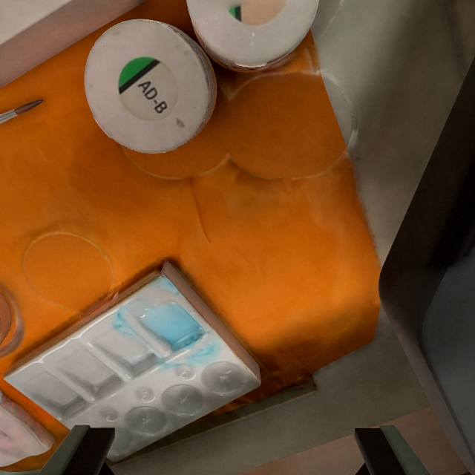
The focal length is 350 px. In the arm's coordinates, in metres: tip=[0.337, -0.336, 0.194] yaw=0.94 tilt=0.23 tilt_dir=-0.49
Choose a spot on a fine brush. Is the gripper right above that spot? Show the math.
Fine brush: pixel (18, 111)
Spot straight below the gripper: (229, 237)
Offset right in the image ≈ -0.124 m
Offset up in the image ≈ 0.087 m
Image right, in the arm's axes = (cos(yaw), sin(yaw)) = (cos(0.94), sin(0.94)) = (0.590, 0.808)
Image up, in the arm's axes = (-sin(yaw), cos(yaw)) = (-0.808, 0.590)
Move = offset right · image right + offset up · image up = -0.124 · (0.590, 0.808) + 0.087 · (-0.808, 0.590) = (-0.143, -0.049) m
New position = tip + move = (0.337, -0.336) + (-0.143, -0.049) = (0.194, -0.385) m
Distance to move = √((-0.143)² + (-0.049)²) = 0.151 m
Lined up (within 0.02 m)? 0.151 ≥ 0.02, so no
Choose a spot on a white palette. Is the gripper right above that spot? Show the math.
White palette: pixel (176, 375)
Spot straight below the gripper: (229, 237)
Offset right in the image ≈ -0.043 m
Offset up in the image ≈ -0.112 m
Image right, in the arm's axes = (cos(yaw), sin(yaw)) = (cos(0.94), sin(0.94)) = (0.590, 0.808)
Image up, in the arm's axes = (-sin(yaw), cos(yaw)) = (-0.808, 0.590)
Move = offset right · image right + offset up · image up = -0.043 · (0.590, 0.808) + (-0.112) · (-0.808, 0.590) = (0.065, -0.101) m
New position = tip + move = (0.337, -0.336) + (0.065, -0.101) = (0.402, -0.437) m
Distance to move = √(0.065² + (-0.101)²) = 0.120 m
Lined up (within 0.02 m)? 0.120 ≥ 0.02, so no
